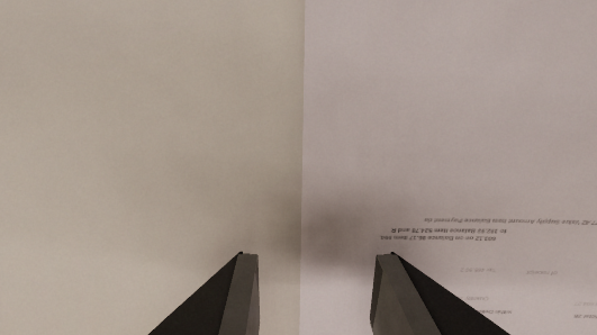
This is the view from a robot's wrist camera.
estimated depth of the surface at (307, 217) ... 115mm
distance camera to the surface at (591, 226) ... 117mm
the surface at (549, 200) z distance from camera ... 114mm
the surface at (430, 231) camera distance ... 118mm
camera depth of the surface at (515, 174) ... 111mm
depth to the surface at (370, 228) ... 117mm
